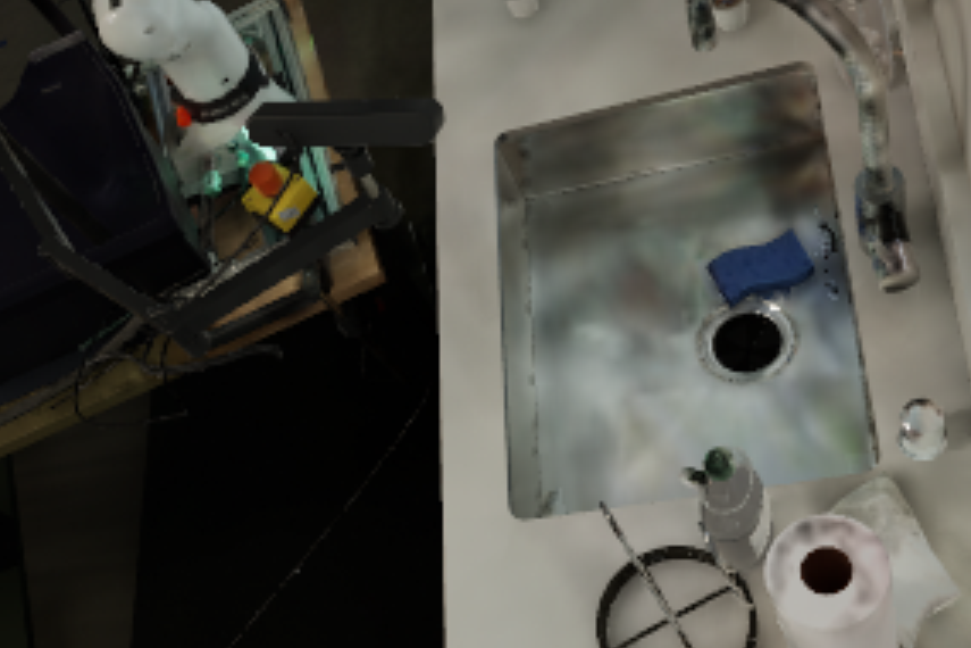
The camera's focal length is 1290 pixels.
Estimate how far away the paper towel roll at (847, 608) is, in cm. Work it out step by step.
Actual size: about 9.2 cm
Endpoints: (776, 615), (892, 605)
Apparent size = sqrt((892 - 776)^2 + (615 - 605)^2) = 116 px
Distance = focal length * actual size / apparent size = 1290 * 9.2 / 116 = 102.3 cm
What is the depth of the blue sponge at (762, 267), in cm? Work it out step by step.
Actual size: about 11.6 cm
Endpoints: (716, 285), (803, 252)
Apparent size = sqrt((803 - 716)^2 + (285 - 252)^2) = 93 px
Distance = focal length * actual size / apparent size = 1290 * 11.6 / 93 = 160.9 cm
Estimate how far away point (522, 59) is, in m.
1.733
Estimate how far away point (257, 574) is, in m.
2.585
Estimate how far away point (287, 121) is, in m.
1.106
